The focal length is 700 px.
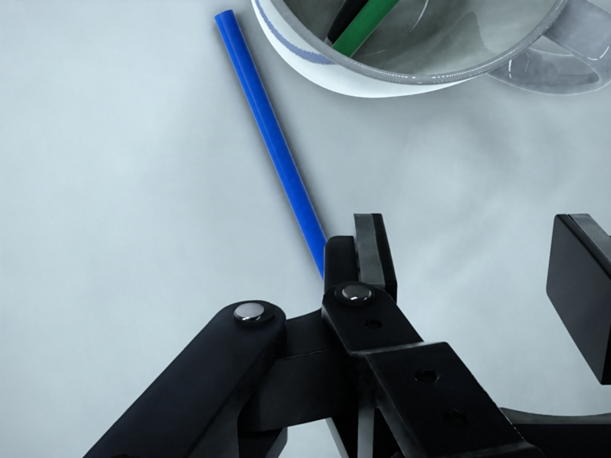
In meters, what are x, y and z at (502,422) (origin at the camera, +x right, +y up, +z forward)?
(0.023, -0.023, 0.083)

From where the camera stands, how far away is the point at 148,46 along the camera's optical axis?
268 mm

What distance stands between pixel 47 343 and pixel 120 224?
0.06 meters

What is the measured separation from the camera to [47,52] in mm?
265

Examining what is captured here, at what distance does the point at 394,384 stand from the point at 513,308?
217 mm

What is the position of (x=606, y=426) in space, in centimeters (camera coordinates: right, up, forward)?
(4.0, -2.6, 9.2)

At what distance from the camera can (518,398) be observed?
0.976 feet

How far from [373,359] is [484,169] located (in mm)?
206

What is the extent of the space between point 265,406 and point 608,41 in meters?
0.15

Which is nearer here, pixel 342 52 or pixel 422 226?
pixel 342 52

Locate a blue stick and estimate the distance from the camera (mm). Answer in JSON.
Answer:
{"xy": [281, 165], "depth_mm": 270}

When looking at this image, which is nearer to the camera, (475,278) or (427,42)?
(427,42)

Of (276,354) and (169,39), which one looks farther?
(169,39)

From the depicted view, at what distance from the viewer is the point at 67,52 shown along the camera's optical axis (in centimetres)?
26.5

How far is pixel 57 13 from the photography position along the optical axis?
26.4cm

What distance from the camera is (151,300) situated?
27.7 centimetres

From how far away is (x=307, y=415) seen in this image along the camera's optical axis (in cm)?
11.9

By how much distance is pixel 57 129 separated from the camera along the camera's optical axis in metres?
0.27
